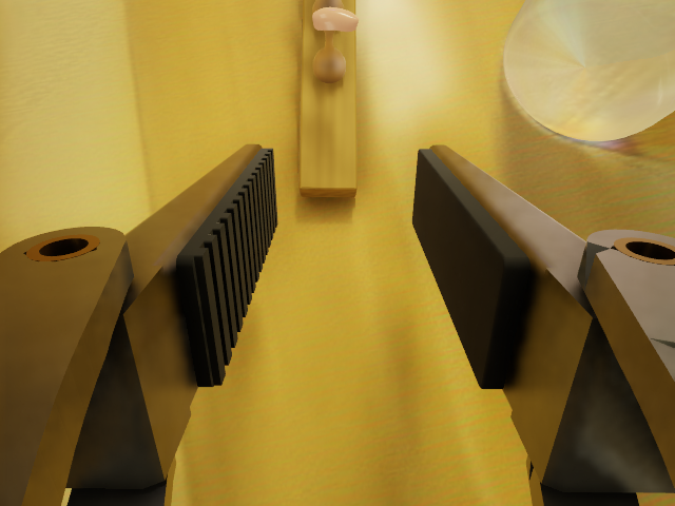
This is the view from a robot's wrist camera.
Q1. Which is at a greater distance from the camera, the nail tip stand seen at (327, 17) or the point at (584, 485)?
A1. the nail tip stand seen at (327, 17)

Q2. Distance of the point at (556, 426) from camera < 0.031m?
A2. no

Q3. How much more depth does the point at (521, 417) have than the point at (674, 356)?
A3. 0.03m

